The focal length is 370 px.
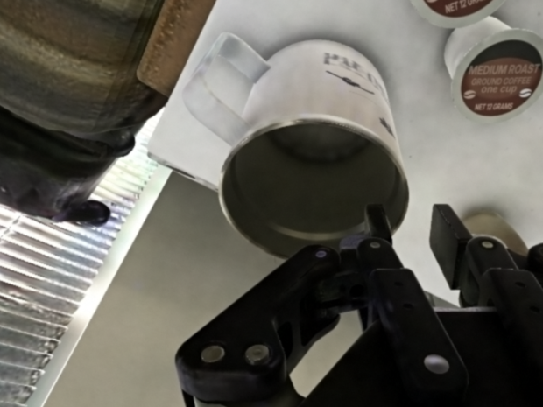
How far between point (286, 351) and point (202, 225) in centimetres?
70.5

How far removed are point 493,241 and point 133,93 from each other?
1.055 feet

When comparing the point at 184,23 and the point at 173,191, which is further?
the point at 173,191

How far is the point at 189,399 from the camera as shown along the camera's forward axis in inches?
3.54

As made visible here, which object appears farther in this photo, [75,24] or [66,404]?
[66,404]

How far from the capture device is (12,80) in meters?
0.32

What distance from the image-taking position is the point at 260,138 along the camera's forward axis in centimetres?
24.4

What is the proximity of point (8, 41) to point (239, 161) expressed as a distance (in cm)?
21.1

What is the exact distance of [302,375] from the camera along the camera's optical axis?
2.261ft

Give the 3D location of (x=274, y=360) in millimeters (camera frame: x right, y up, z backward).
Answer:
(1, -33, -80)

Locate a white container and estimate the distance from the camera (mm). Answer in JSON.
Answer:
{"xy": [281, 190], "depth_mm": 234}

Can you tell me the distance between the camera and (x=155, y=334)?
61.5 centimetres

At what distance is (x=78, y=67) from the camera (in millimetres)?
309

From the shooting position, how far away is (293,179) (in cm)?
24.7

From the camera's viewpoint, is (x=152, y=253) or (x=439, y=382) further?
(x=152, y=253)

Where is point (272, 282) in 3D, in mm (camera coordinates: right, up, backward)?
(1, -22, -106)

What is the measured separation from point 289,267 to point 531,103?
16.2 centimetres

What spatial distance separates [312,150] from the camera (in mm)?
263
